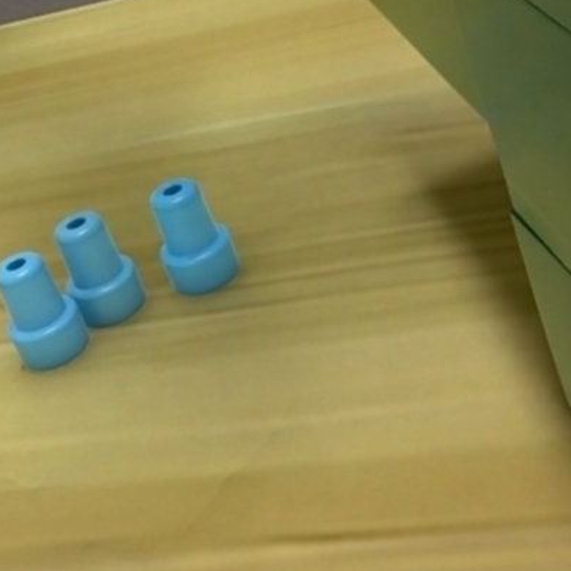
Depth-wise, of pixel [439, 508] and pixel [156, 253], the nearer is pixel [439, 508].
The real-world distance between the blue stepped cylinder @ [28, 295] and pixel [76, 521] is approximately 0.094 metres.
Measured point to point, pixel [87, 225] and pixel [94, 393] are 0.061 metres apart.
The depth of the blue stepped cylinder @ [28, 295] is 0.471 metres.
Of pixel [377, 46] and pixel [76, 521], the more remote from the camera is pixel [377, 46].
